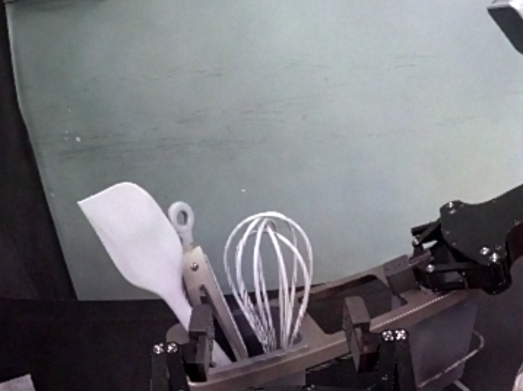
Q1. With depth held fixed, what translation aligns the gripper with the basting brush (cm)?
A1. Left by 27.6 cm, then down by 22.4 cm.

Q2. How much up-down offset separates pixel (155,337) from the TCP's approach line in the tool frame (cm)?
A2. Down by 23.0 cm.

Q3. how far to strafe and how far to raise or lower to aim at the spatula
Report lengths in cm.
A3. Left by 7.3 cm, then up by 1.7 cm.

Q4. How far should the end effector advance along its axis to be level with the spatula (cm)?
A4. 4.5 cm.

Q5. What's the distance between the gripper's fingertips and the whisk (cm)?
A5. 5.3 cm.

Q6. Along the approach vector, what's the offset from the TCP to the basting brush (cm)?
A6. 10.5 cm.

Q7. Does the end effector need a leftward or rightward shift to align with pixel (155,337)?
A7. Left.

